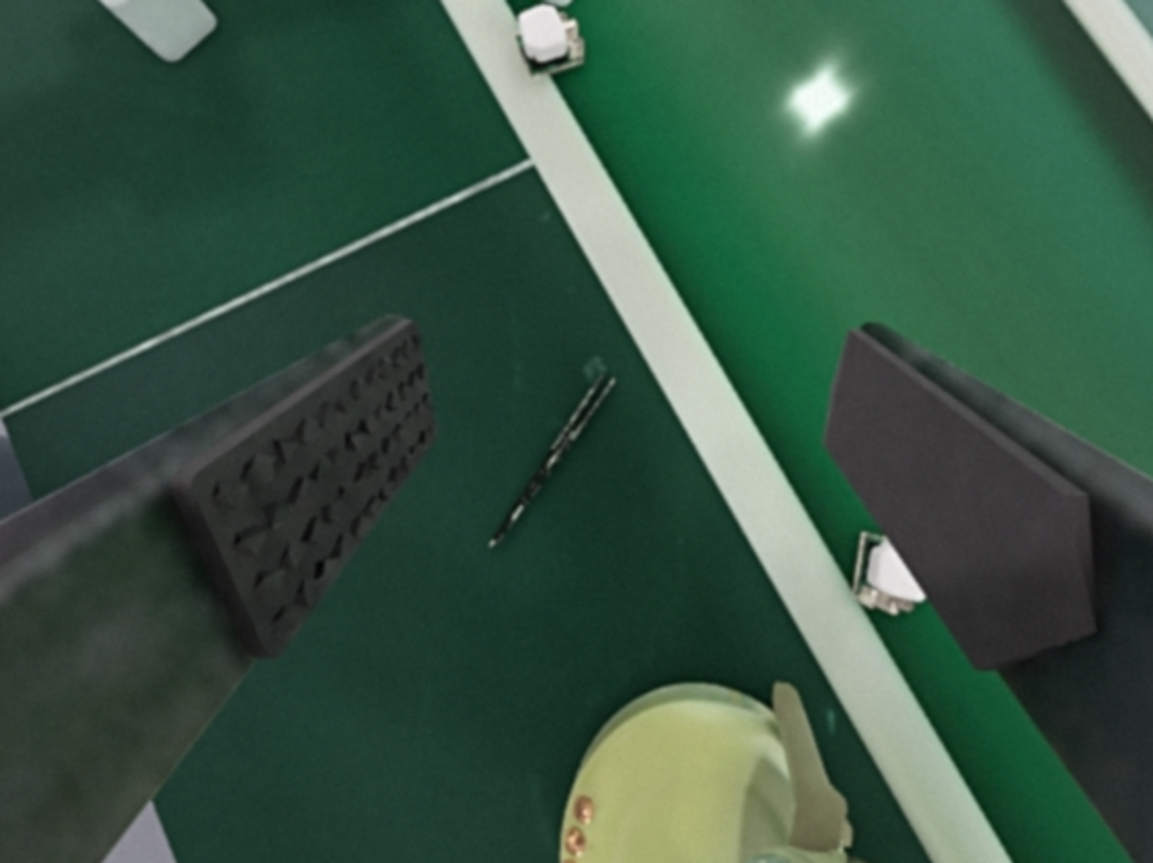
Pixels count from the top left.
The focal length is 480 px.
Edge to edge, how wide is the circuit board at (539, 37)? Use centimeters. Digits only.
4.6

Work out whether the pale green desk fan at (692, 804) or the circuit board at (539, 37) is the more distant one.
circuit board

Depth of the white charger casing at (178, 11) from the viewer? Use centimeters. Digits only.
32.4

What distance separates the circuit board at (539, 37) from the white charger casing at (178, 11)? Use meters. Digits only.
0.243

